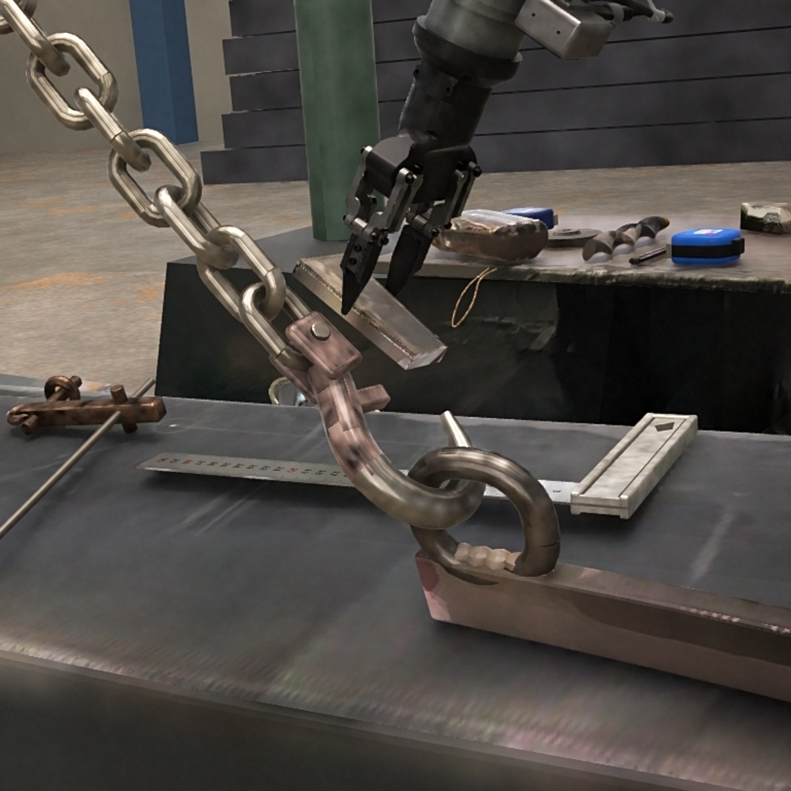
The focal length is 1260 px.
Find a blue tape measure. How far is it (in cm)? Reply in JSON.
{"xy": [689, 249], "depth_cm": 126.6}
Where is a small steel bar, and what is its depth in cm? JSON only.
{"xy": [375, 301], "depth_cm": 88.6}
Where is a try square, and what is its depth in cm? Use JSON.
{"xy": [627, 471], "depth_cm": 55.7}
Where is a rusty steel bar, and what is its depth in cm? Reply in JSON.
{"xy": [542, 612], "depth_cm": 47.4}
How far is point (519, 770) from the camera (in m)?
0.456
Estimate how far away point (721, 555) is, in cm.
50.6
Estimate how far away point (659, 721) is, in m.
0.447
